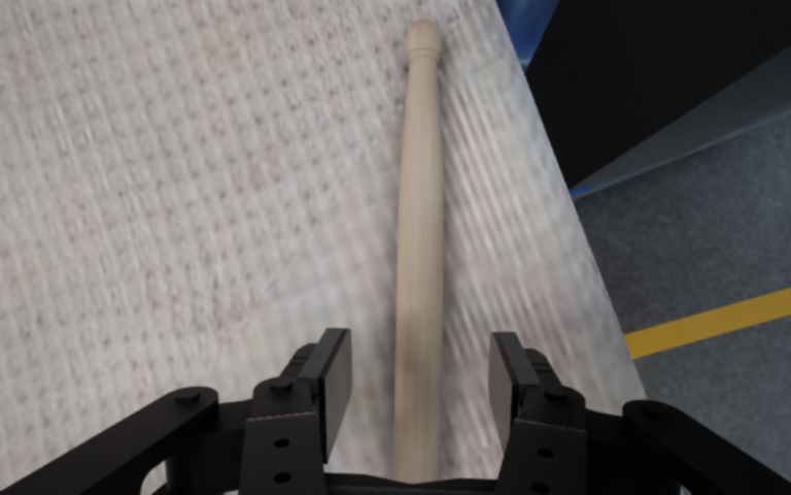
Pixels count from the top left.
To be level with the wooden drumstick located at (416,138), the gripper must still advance 50 mm.
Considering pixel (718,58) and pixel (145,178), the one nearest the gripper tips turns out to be pixel (145,178).
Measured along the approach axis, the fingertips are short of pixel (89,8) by 79 mm.
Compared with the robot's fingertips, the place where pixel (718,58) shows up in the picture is higher.
